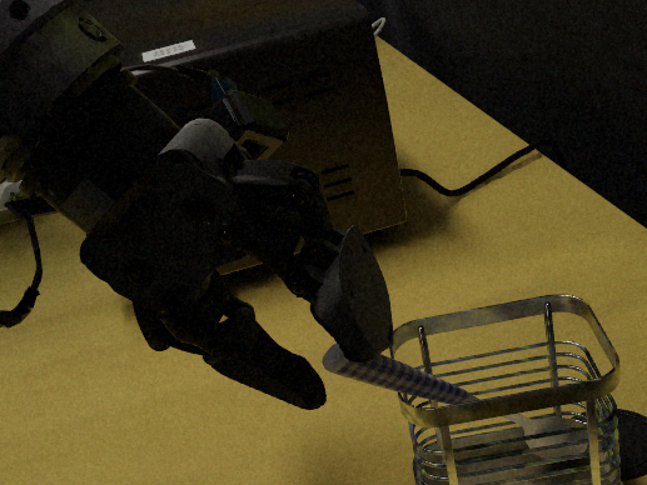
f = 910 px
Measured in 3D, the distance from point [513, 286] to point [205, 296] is 35 cm.
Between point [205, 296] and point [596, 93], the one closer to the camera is point [205, 296].
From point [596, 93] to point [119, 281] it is 69 cm.
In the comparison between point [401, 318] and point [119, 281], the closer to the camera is point [119, 281].
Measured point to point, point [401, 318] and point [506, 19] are 54 cm apart.
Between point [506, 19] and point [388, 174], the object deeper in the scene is point [506, 19].
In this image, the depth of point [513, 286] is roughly 67 cm.
